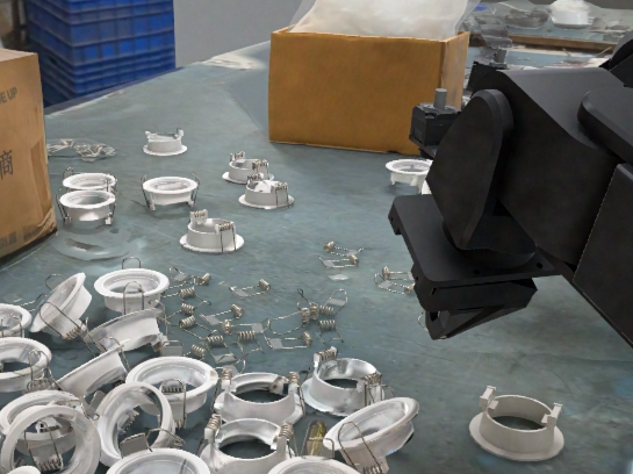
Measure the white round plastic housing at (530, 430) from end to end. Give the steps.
Physical span ≈ 5.9 cm
Endpoints: (475, 416), (563, 439)
Span in the image = √((563 - 475)² + (439 - 416)²) = 91 px
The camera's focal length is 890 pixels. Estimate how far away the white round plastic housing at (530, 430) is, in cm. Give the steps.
Depth = focal length · physical span / span in the image = 890 · 5.9 / 91 = 57.7 cm
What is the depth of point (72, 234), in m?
0.942
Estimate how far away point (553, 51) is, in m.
2.017
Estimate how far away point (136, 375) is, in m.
0.617
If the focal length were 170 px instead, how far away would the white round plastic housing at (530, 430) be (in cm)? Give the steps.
Depth = focal length · physical span / span in the image = 170 · 5.9 / 91 = 11.0 cm
